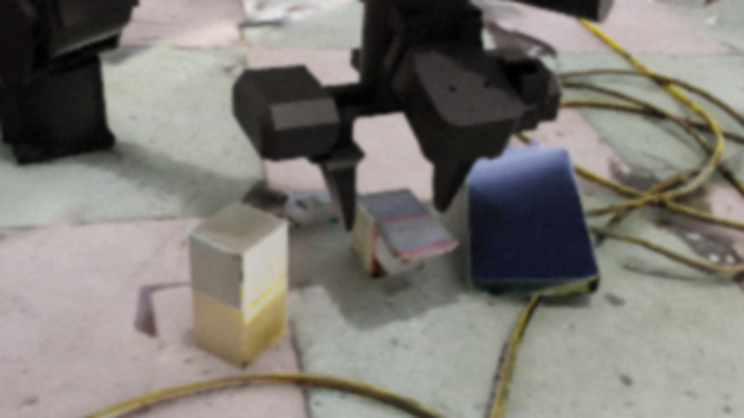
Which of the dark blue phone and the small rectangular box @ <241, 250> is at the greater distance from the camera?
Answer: the dark blue phone
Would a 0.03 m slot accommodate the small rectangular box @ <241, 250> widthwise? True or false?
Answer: false
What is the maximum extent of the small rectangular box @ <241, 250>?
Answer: 0.088 m
